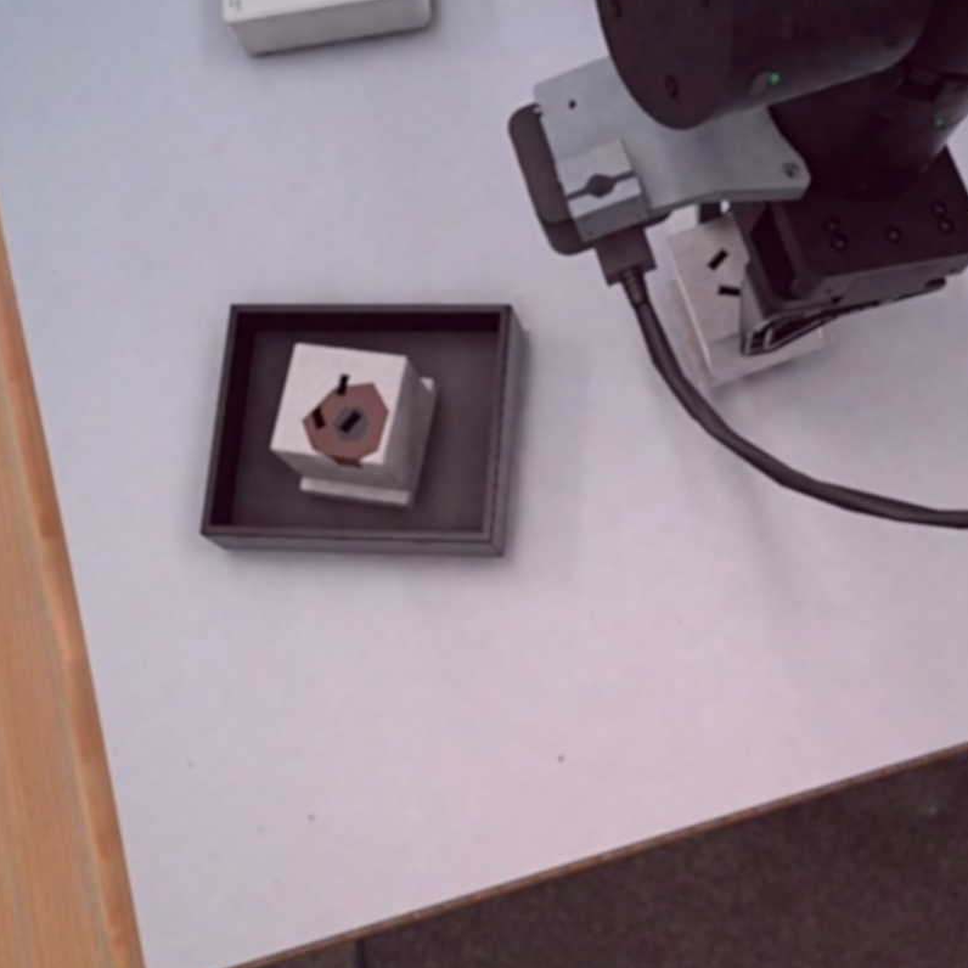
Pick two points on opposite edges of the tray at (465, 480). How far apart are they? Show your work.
True size ≈ 12.3 cm
Opposite edges: (214, 422), (514, 430)
Size in pixels = √((514 - 214)² + (430 - 422)²) = 300 px
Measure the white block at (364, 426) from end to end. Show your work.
True size ≈ 6.1 cm
Opposite edges: (279, 409), (426, 440)
Size in pixels = √((426 - 279)² + (440 - 409)²) = 150 px
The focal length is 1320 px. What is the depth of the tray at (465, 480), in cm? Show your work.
Depth = focal length × true size / size in pixels = 1320 × 12.3 / 300 = 54.1 cm
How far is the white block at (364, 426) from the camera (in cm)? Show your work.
Depth = focal length × true size / size in pixels = 1320 × 6.1 / 150 = 53.7 cm
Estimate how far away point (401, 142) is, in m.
0.58
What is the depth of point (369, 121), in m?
0.59
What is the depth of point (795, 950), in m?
1.06
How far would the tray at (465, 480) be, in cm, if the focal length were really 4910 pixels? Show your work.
Depth = focal length × true size / size in pixels = 4910 × 12.3 / 300 = 201.3 cm
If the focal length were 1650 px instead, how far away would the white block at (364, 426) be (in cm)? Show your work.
Depth = focal length × true size / size in pixels = 1650 × 6.1 / 150 = 67.1 cm
